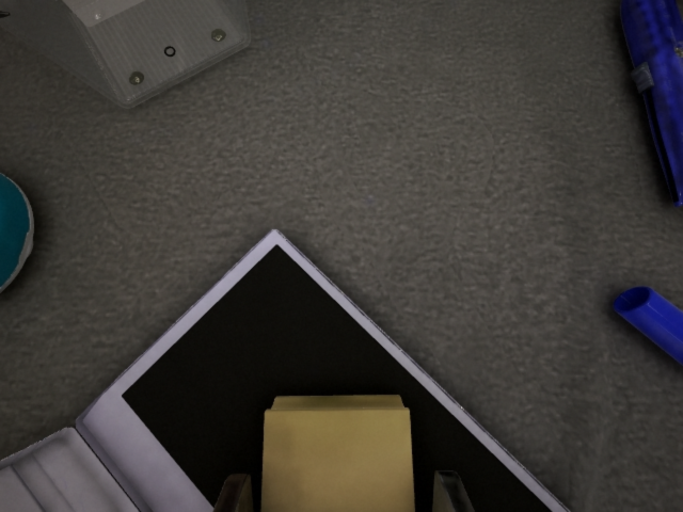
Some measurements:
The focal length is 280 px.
Need depth of the point at (x=303, y=506) from the camera. Use a full sentence.
The picture puts the point at (x=303, y=506) at a depth of 9.4 centimetres.

Need depth of the point at (x=228, y=224) from the camera. Use a full sentence.
The picture puts the point at (x=228, y=224) at a depth of 14.6 centimetres.

Need depth of the point at (x=448, y=194) from the camera. Use a full sentence.
The picture puts the point at (x=448, y=194) at a depth of 14.7 centimetres.

Need depth of the point at (x=354, y=99) from the camera. Use a full sentence.
The picture puts the point at (x=354, y=99) at a depth of 15.8 centimetres.

Need depth of the point at (x=78, y=474) from the camera. Use a full sentence.
The picture puts the point at (x=78, y=474) at a depth of 11.6 centimetres.

